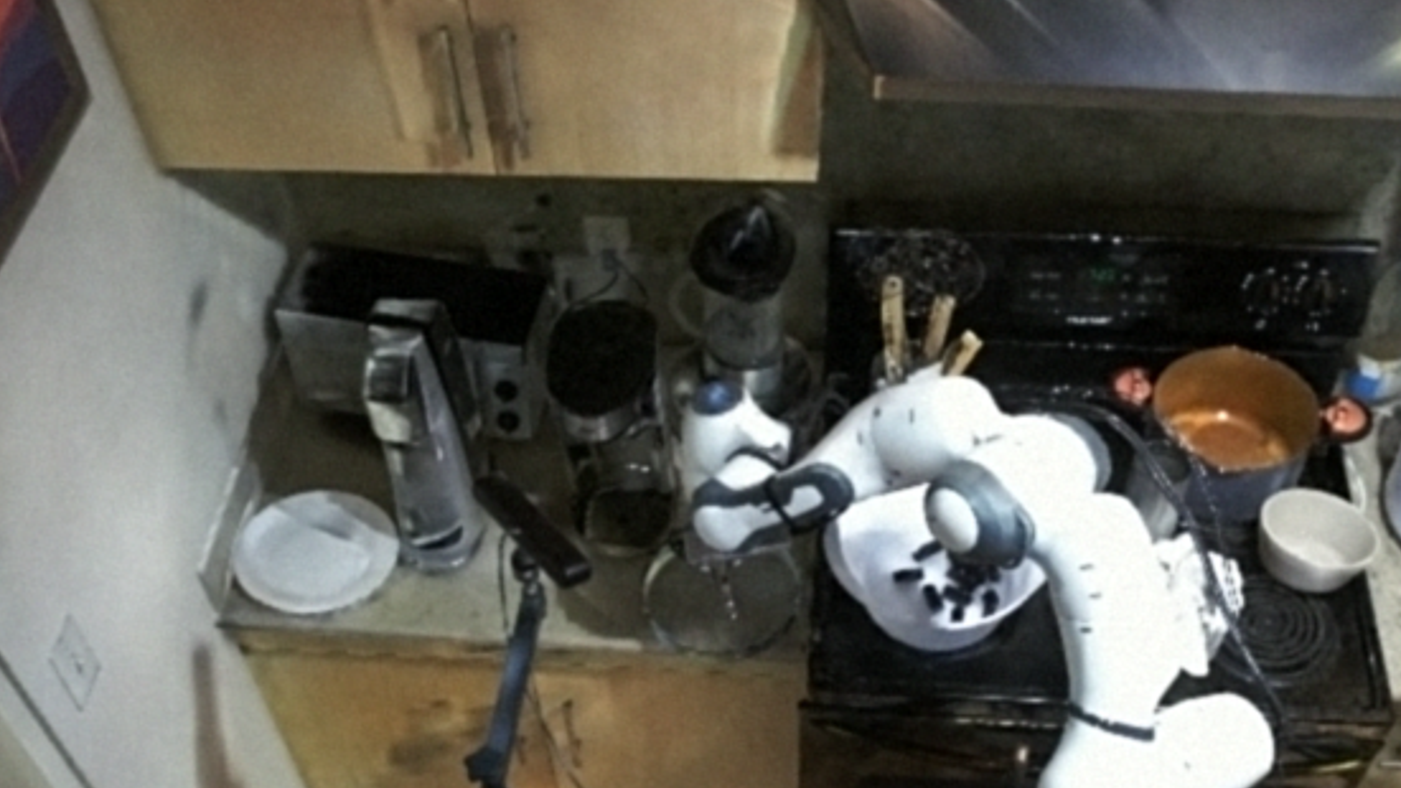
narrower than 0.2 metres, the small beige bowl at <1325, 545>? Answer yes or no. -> yes
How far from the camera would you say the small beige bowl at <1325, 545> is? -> 2.21 metres
